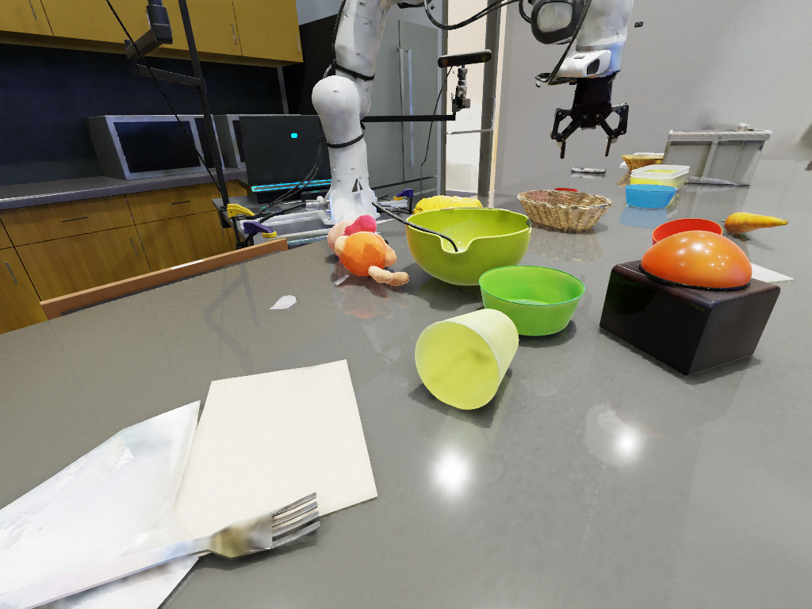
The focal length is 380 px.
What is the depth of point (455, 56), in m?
1.206
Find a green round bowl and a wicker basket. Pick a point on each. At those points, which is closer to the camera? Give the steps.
Green round bowl: pixel (547, 303), depth ≈ 48.9 cm
Wicker basket: pixel (581, 214), depth ≈ 78.3 cm
Comparison: 48.9 < 78.3
Closer: green round bowl
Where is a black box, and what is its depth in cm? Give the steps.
Pixel: (687, 279)
Opposite edges: (655, 359), (725, 237)
Span in the image = sqrt((725 - 655)^2 + (359 - 237)^2) = 141 px
True span ≈ 12.8 cm
Depth = focal length * true span / span in the image = 380 * 12.8 / 141 = 34.5 cm
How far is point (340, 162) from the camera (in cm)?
107.0
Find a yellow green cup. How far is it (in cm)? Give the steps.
Pixel: (465, 367)
Opposite edges: (440, 400), (484, 309)
Span in the image = sqrt((484 - 440)^2 + (400 - 309)^2) = 101 px
True span ≈ 9.2 cm
Depth = focal length * true span / span in the image = 380 * 9.2 / 101 = 34.6 cm
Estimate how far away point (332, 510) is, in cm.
24.0
